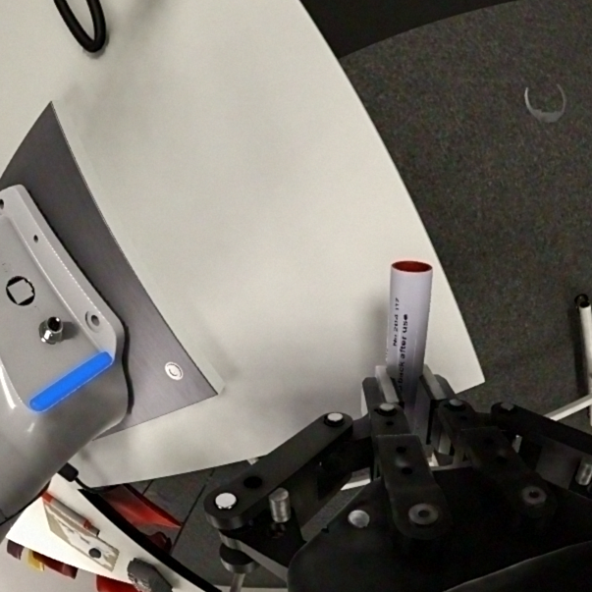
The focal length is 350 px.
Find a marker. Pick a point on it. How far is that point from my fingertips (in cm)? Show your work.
Where the fingertips would meet: at (400, 383), depth ≈ 16.5 cm
Marker: at (402, 335), depth ≈ 13.9 cm
Ahead = object depth − fingertip depth = 13.9 − 16.5 = -2.6 cm
Right of the fingertips ≈ -0.4 cm
Down from the fingertips ≈ -2.6 cm
Total distance = √(ahead² + right² + down²) = √((-2.6)² + (-0.4)² + (-2.6)²) = 3.7 cm
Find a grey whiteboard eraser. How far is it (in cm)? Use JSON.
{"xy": [139, 572], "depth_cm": 47.1}
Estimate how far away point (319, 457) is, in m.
0.096
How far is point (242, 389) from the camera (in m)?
0.246
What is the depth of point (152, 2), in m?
0.137
